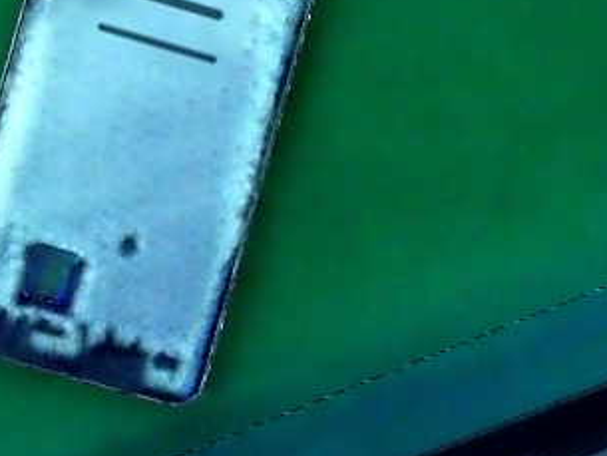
[request] Need depth of the surface at (325,335) from the camera.
A: 7.6 in
B: 2.6 in
C: 5.3 in
D: 3.7 in
[reply] A
[request] What depth would a depth sensor at the camera report for the surface at (8,285)?
A: 7.2 in
B: 12.4 in
[reply] A
[request] what depth is the surface at (558,114) at
A: 5.2 in
B: 8.1 in
[reply] B
[request] Depth of the surface at (301,295) from the viewer?
A: 7.7 in
B: 15.3 in
[reply] A
